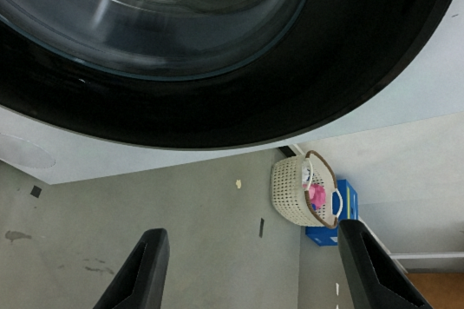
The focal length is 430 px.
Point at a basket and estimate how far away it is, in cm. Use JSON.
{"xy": [318, 162], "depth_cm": 160.0}
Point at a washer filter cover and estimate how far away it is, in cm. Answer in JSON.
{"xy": [3, 147], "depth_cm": 61.6}
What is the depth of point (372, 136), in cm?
150.5
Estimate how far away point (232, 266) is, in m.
1.213
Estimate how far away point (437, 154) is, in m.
1.551
